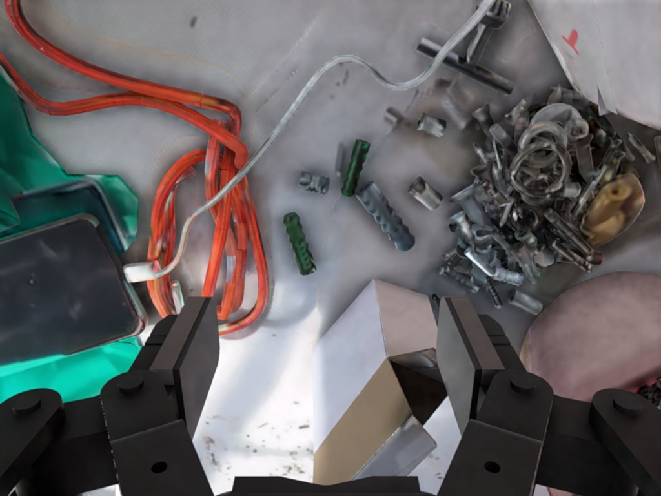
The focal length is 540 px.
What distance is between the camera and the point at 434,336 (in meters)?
0.271

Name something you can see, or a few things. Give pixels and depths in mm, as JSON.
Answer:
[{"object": "orange coiled cable", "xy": [233, 153], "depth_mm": 274}, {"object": "short green wall plug", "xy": [355, 168], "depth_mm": 277}]

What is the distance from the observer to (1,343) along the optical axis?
30.4 centimetres

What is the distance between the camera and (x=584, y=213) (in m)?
0.276

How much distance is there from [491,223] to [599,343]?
0.082 meters

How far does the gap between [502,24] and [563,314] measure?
159mm

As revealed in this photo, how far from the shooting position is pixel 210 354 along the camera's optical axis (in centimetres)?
14.6

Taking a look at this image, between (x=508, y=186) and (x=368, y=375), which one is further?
(x=508, y=186)

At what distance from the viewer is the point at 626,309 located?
0.922 ft

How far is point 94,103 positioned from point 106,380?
17.2 cm

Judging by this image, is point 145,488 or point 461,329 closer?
point 145,488

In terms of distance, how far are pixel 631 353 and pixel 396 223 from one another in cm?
13.1

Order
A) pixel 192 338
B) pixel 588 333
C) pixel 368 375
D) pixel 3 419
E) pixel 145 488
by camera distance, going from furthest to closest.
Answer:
pixel 588 333, pixel 368 375, pixel 192 338, pixel 3 419, pixel 145 488

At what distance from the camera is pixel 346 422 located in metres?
0.236

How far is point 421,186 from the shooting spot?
27.8 cm

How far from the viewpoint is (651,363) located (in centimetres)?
25.5

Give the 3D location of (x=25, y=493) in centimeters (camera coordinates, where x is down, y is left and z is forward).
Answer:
(4.8, 6.0, 10.6)

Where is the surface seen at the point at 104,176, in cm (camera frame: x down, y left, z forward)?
(-3.8, 11.9, 28.5)
